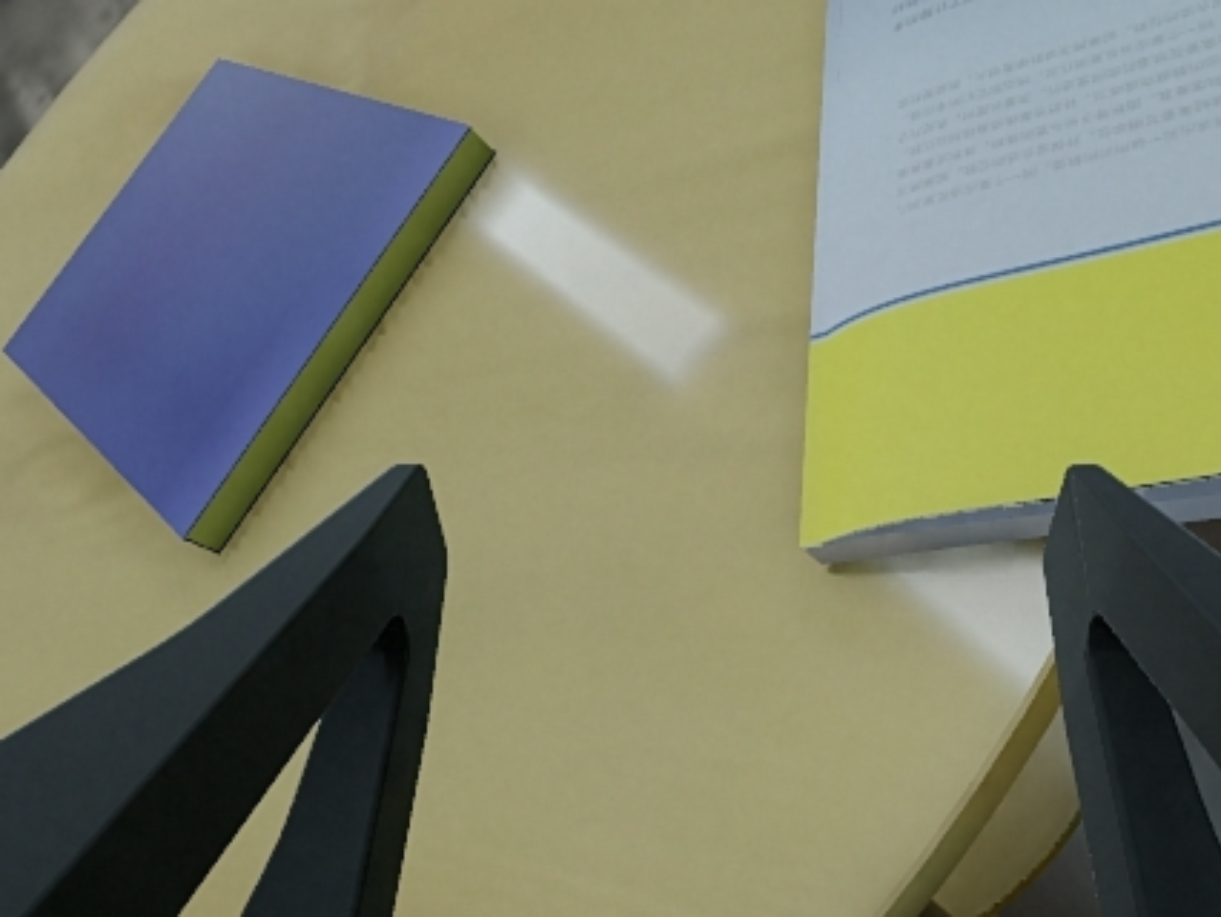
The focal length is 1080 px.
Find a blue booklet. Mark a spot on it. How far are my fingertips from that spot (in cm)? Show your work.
Where the fingertips would meet: at (745, 509), depth ≈ 11.0 cm
Blue booklet: at (299, 253), depth ≈ 34.3 cm
Forward = object depth − fingertip depth = 34.3 − 11.0 = 23.3 cm
Right of the fingertips ≈ -13.9 cm
Down from the fingertips ≈ -7.0 cm
Straight-line distance = √(forward² + right² + down²) = √(23.3² + (-13.9)² + (-7.0)²) = 28.0 cm
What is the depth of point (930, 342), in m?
0.203
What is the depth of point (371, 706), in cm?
9.7
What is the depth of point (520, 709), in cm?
23.5
